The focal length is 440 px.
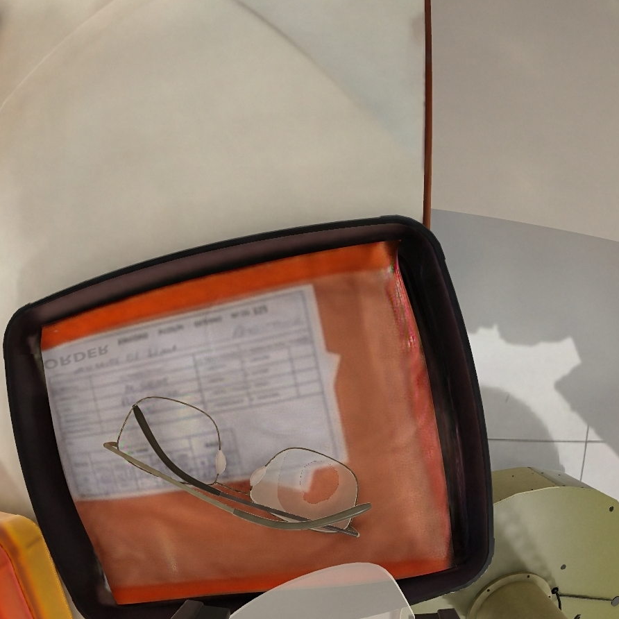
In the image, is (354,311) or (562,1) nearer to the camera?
(354,311)

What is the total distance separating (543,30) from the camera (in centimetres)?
118.2

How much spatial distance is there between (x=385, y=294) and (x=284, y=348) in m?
0.056

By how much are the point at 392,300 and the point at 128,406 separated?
0.494 feet

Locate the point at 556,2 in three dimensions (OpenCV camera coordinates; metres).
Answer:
(0.892, -1.200, 1.192)

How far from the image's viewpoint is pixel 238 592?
0.649 feet

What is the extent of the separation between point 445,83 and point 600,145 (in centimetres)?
55.3

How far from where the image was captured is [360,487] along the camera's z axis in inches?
8.11

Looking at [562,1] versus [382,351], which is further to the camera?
[562,1]

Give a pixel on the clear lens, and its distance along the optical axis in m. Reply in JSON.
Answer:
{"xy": [325, 610], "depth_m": 0.089}

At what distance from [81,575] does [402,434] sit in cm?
19.5

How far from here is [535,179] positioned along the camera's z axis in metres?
1.136

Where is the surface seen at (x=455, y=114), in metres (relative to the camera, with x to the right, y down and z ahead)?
(0.420, -0.588, 1.163)

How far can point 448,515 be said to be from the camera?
0.190 metres

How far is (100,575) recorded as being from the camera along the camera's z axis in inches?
7.99

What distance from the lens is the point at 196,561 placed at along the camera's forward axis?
8.27 inches

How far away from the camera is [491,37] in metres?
1.185

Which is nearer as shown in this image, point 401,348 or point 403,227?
point 403,227
